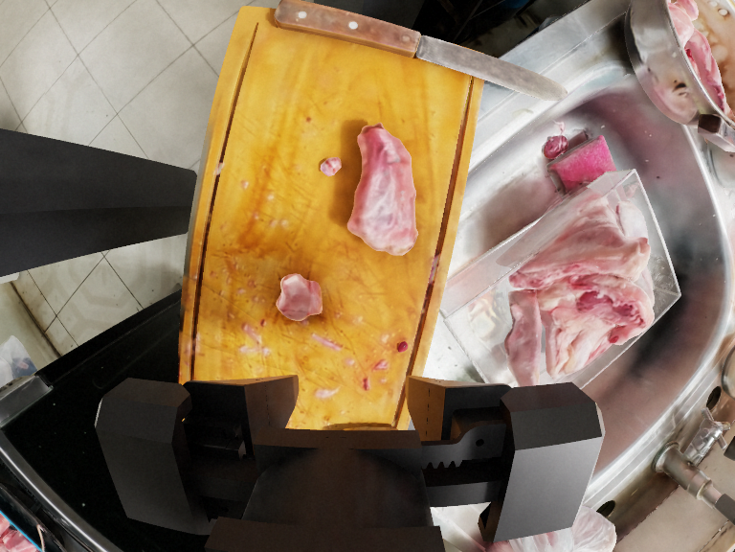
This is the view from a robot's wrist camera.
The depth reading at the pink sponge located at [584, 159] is 0.369 meters.
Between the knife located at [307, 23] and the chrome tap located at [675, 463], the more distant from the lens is the chrome tap.
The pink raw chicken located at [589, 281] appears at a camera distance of 0.314 meters.
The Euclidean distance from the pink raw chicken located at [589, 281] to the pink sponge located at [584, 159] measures 0.152 meters.
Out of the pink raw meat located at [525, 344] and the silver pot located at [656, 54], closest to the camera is the silver pot.
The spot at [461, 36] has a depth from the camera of 1.029 meters.
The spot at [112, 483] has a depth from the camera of 0.368 meters.
